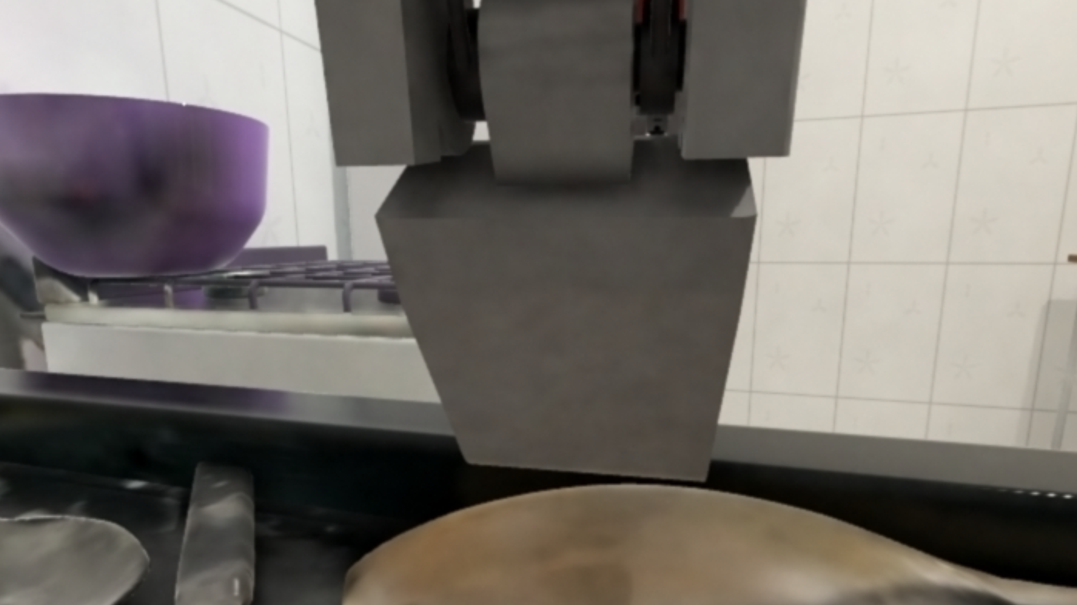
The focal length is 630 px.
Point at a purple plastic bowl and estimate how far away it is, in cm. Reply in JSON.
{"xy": [134, 187], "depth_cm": 60.0}
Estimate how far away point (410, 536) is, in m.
0.126
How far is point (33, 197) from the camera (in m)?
0.586
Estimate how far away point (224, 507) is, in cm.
13.8
